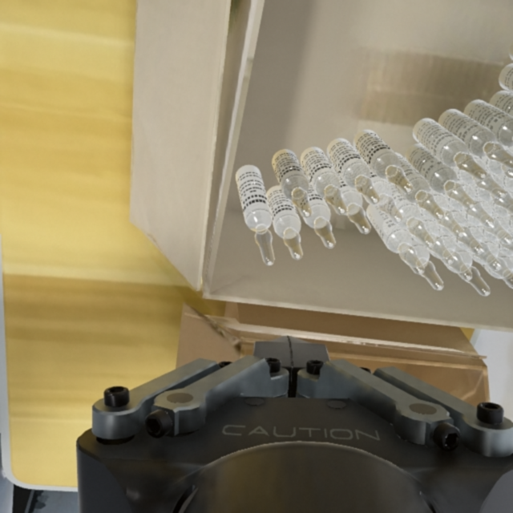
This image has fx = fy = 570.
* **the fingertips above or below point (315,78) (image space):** Below
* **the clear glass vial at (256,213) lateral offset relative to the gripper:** 1.7cm to the left
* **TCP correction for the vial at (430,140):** 9.5cm to the right, 9.0cm up
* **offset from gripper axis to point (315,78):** 2.1cm to the right, 13.2cm up
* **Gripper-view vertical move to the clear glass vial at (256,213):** Up
